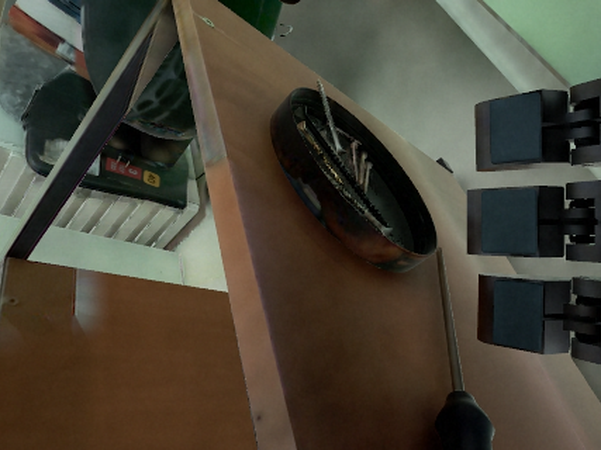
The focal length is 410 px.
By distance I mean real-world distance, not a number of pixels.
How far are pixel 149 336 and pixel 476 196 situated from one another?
41.9cm

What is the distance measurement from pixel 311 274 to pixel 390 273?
0.067 m

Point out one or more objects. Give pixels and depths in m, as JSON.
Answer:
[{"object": "black screw", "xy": [300, 111], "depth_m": 0.238}, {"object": "grey bubble wrap", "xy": [14, 86], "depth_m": 0.835}]

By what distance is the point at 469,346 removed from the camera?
0.228 metres

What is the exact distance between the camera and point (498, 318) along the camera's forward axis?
138 millimetres

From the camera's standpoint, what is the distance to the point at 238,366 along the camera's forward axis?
527 mm

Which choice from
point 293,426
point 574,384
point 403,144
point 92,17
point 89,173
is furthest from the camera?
point 89,173

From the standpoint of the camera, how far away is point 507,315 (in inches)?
5.37

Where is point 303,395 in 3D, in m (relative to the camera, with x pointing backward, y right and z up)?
(-0.122, 0.001, -0.050)

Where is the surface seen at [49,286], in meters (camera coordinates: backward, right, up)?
(-0.429, -0.251, -0.061)

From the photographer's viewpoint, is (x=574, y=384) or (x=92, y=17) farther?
(x=92, y=17)

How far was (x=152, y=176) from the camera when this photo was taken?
913mm

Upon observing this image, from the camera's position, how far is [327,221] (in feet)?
0.621

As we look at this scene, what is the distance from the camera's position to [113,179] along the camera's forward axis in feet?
2.778

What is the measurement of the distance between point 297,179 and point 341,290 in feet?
0.182

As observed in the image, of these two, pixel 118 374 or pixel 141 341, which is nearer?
pixel 118 374

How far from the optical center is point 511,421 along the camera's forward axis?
0.685 ft

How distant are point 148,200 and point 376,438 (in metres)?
0.863
